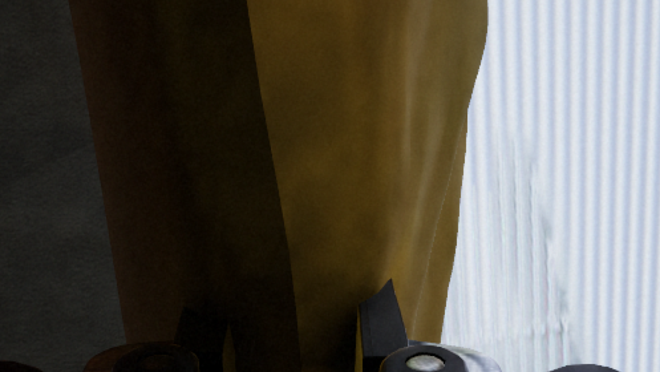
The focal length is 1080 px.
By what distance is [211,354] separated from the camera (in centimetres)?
14.4

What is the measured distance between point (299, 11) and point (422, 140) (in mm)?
52

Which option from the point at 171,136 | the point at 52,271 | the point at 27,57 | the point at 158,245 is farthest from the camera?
the point at 52,271

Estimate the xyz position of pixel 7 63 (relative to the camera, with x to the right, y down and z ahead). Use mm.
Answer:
(-204, -78, 674)

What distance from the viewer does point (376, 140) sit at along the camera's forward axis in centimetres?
14.7

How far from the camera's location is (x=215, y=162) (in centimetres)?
13.6

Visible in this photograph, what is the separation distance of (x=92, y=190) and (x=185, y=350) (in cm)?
63.1

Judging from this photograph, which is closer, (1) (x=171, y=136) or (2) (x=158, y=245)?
(1) (x=171, y=136)

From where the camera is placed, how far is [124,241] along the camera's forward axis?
18.8 centimetres

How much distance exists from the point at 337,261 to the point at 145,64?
4.1cm

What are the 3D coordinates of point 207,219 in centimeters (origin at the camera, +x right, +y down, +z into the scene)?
(-1.6, 0.5, 14.3)

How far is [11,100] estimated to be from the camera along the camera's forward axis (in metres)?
0.685

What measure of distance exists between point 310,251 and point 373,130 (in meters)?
0.019

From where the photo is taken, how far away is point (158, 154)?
5.59 inches

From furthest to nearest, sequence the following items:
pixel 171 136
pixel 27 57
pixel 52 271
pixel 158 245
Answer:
pixel 52 271 > pixel 27 57 > pixel 158 245 > pixel 171 136

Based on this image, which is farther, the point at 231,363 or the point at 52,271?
the point at 52,271

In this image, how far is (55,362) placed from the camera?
2.530 ft

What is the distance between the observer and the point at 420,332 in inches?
8.72

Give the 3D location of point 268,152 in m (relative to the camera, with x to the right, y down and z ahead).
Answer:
(-0.008, -0.004, 0.134)

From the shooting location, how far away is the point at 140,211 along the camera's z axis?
0.161 meters

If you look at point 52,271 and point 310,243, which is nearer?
point 310,243

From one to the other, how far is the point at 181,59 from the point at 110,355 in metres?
0.047
